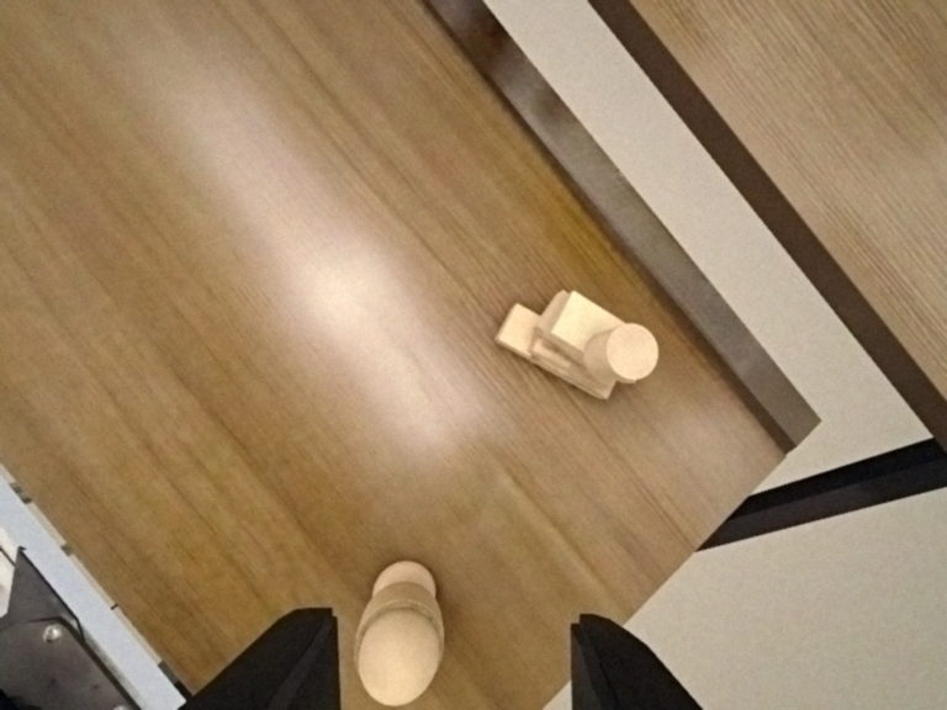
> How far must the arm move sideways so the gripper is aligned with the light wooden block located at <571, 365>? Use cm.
right 7.0 centimetres
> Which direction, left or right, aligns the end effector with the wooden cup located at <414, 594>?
left
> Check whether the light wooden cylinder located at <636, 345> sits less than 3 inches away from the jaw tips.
nope
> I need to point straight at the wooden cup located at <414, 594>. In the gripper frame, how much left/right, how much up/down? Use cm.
left 2.9 centimetres, then down 7.0 centimetres
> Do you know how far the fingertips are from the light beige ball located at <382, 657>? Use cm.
12.8 centimetres
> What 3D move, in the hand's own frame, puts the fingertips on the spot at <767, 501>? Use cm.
right 22.0 centimetres, then down 4.6 centimetres, then forward 19.1 centimetres
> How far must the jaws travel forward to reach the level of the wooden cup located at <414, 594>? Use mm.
122 millimetres
